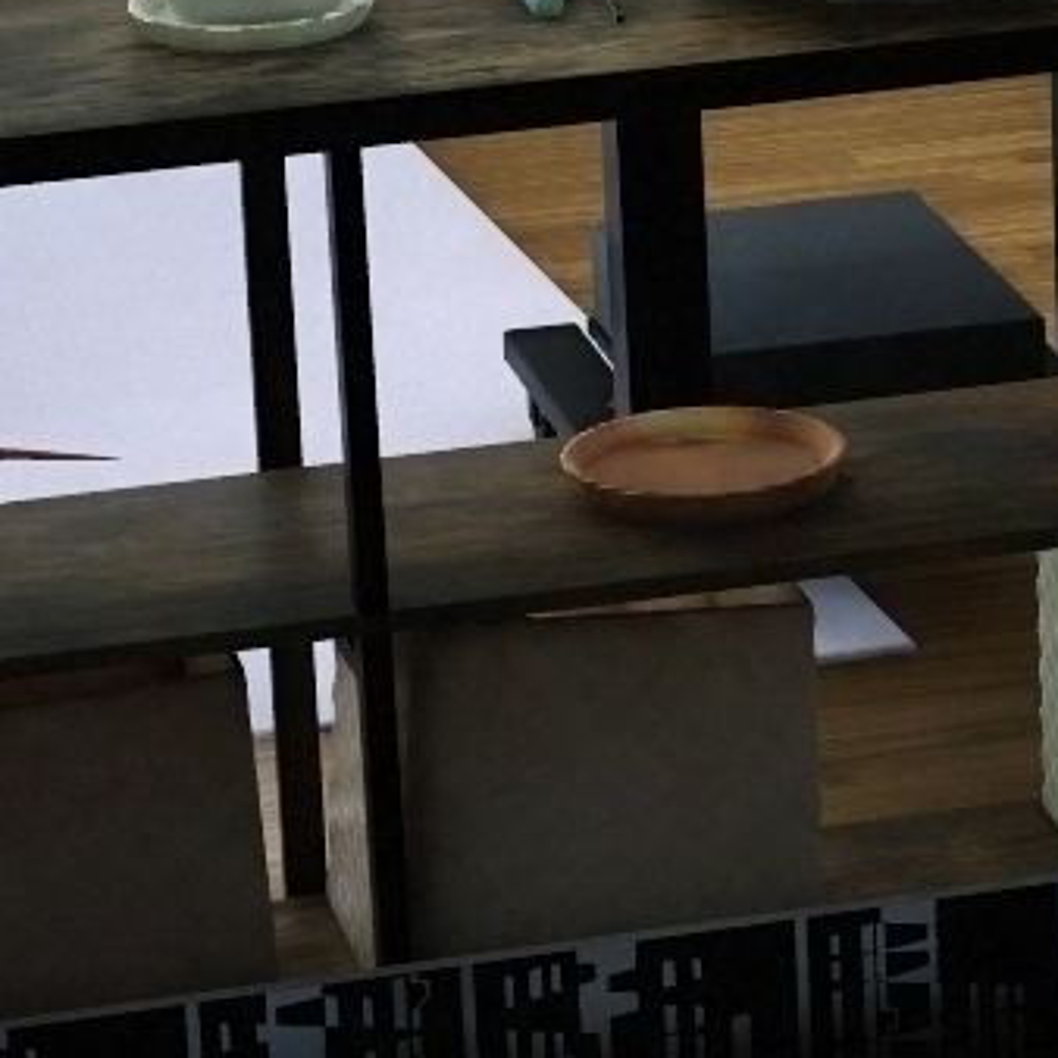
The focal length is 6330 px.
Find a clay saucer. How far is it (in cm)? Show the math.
Position in the image: (693, 446)
Endpoints: (563, 464), (842, 464)
Span in pixels = 842 - 563 = 279 px
Physical span ≈ 18.9 cm
Distance from the camera = focal length × physical span / span in pixels = 6330 × 18.9 / 279 = 428.8 cm
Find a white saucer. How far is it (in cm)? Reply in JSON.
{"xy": [320, 26], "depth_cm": 407.4}
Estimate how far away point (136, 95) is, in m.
3.977
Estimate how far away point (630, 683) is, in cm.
417.3
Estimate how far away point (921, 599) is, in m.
5.284
